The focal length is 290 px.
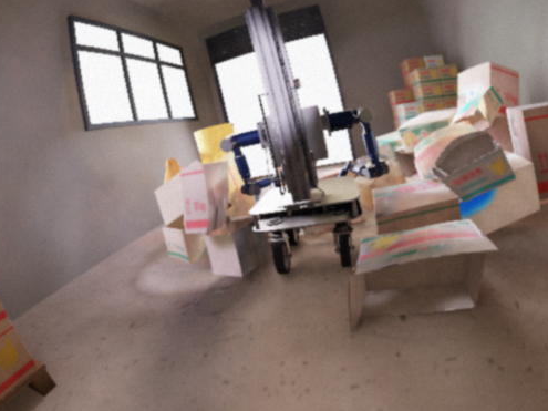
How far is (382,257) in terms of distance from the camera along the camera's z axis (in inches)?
33.73

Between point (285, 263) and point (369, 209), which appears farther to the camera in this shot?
point (369, 209)

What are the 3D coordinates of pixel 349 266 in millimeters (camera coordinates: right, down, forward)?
(356, 284, 1328)

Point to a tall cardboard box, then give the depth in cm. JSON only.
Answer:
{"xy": [208, 182], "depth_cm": 132.6}

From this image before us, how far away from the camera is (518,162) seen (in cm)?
106.6

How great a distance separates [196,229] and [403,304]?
957 mm

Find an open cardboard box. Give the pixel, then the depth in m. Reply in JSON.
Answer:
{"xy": [443, 265], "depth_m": 0.997}

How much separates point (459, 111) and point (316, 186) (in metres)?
1.154

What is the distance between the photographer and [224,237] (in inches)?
57.34

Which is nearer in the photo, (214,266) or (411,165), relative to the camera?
(214,266)

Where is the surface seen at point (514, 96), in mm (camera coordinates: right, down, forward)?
(1696, -754, 1473)

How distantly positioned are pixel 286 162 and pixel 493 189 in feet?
3.237

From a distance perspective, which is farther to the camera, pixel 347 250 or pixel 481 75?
pixel 481 75

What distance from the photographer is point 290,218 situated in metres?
1.409

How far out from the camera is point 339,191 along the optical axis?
4.538 ft

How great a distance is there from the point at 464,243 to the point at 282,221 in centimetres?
82.8

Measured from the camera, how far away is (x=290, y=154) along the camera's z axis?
4.063 feet

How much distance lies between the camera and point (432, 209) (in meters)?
1.115

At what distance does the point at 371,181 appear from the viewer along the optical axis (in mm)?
1841
